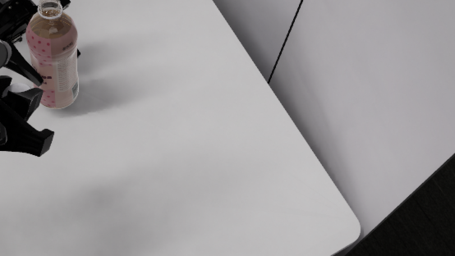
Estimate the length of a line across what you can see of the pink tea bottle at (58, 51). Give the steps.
Physical span ≈ 6.3 cm
Edges: (29, 52), (77, 51)
Span in pixels = √((77 - 29)² + (52 - 51)²) = 48 px
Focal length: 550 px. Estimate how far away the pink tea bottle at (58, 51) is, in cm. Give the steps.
Depth = focal length · physical span / span in pixels = 550 · 6.3 / 48 = 72.2 cm
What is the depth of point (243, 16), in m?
1.184
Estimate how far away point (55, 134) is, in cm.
84.4
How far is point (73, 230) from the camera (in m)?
0.765
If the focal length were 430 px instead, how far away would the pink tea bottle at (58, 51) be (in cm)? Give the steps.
Depth = focal length · physical span / span in pixels = 430 · 6.3 / 48 = 56.4 cm
